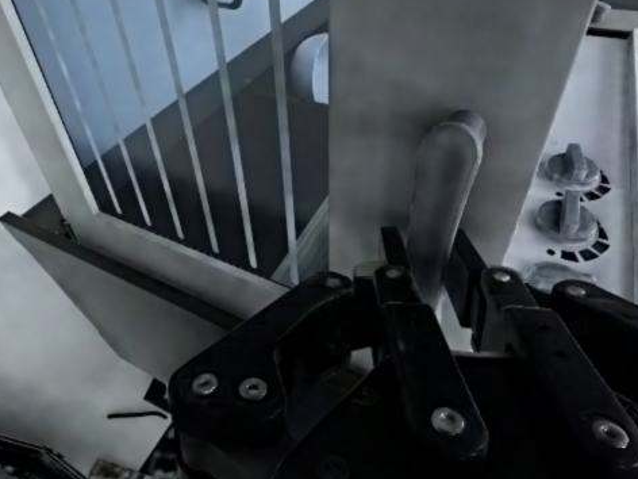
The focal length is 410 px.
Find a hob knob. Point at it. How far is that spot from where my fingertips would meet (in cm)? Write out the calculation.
Where the fingertips would meet: at (421, 251), depth ≈ 16.8 cm
Hob knob: at (554, 223), depth ≈ 32.3 cm
Ahead = object depth - fingertip depth = 32.3 - 16.8 = 15.5 cm
Right of the fingertips ≈ 14.5 cm
Down from the fingertips ≈ -0.2 cm
Straight-line distance = √(ahead² + right² + down²) = √(15.5² + 14.5² + (-0.2)²) = 21.2 cm
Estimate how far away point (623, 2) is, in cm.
62.4
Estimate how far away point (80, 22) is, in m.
0.220
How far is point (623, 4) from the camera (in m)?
0.623
